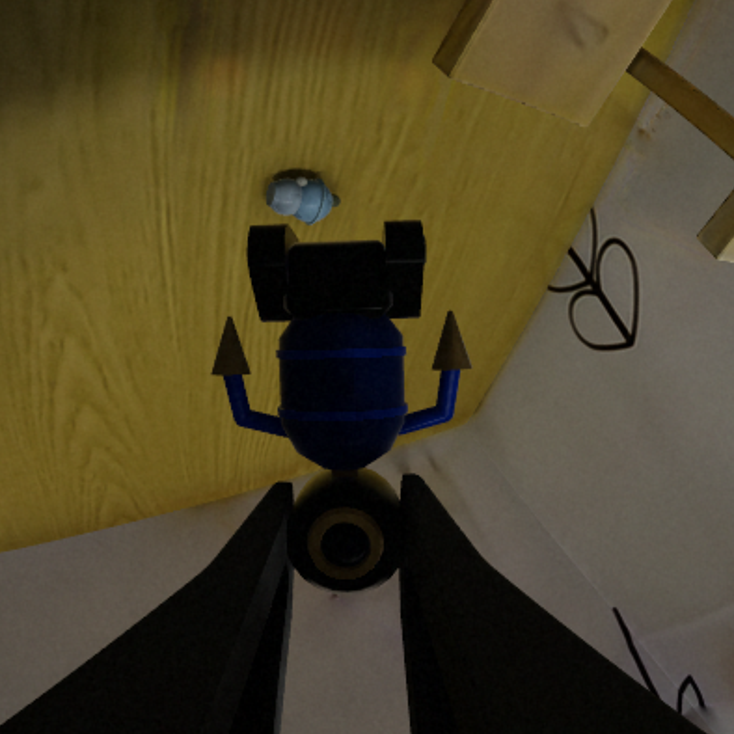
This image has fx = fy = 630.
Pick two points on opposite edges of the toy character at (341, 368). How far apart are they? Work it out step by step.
Physical size ≈ 5.7 cm
Opposite edges: (292, 229), (404, 545)
Size in the image = √((404 − 292)² + (545 − 229)²) = 335 px
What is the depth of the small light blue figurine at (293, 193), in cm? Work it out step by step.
Physical size ≈ 3.1 cm
Opposite edges: (268, 184), (331, 208)
Size in the image = √((331 − 268)² + (208 − 184)²) = 67 px
Distance from the camera = focal length × physical size ÷ size in the image = 630 × 3.1 ÷ 67 = 29.1 cm
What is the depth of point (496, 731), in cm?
4.3
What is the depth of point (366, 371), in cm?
9.6
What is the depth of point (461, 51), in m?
0.142
